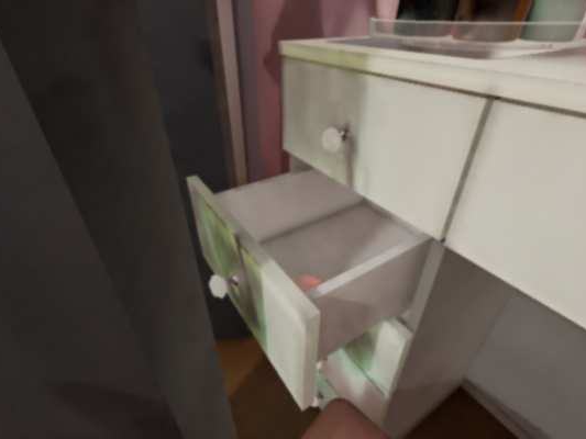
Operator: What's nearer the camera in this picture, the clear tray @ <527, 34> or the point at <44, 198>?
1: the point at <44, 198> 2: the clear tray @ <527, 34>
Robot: 1
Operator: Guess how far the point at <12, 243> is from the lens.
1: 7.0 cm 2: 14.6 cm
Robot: 2
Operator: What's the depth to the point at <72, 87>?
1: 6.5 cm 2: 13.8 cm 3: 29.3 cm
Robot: 2
